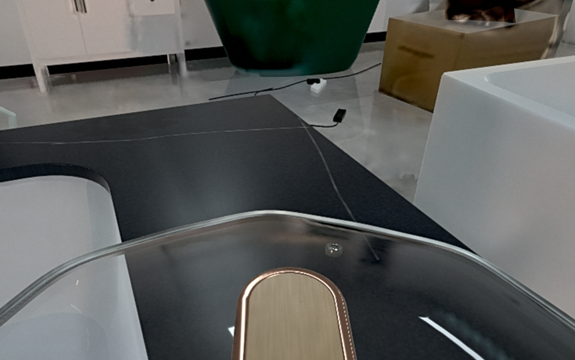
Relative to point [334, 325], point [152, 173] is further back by 22.0 cm.
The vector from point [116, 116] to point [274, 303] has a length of 37.8 cm.
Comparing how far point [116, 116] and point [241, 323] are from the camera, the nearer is point [241, 323].
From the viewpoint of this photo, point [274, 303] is 12.9 cm away.
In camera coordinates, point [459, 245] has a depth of 27.3 cm.
